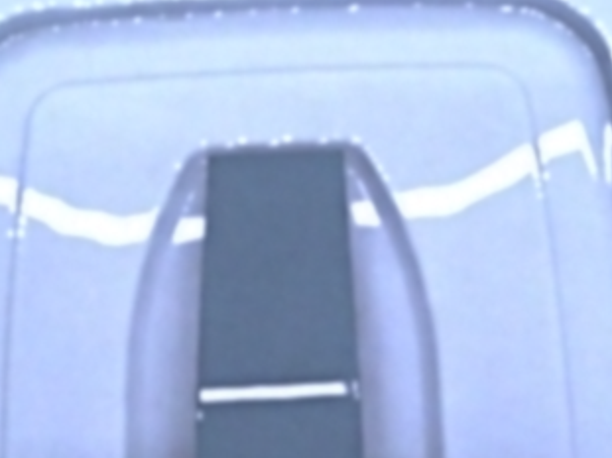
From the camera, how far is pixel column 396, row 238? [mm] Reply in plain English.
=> 127 mm from the camera.
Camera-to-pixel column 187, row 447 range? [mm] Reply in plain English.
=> It's 116 mm away.
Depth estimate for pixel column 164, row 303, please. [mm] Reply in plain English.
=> Around 124 mm.
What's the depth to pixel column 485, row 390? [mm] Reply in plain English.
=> I'd estimate 117 mm.
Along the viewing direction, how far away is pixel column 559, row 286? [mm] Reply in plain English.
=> Pixel column 559, row 286 sits about 126 mm away.
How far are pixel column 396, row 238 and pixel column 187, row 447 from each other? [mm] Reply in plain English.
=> About 50 mm apart.
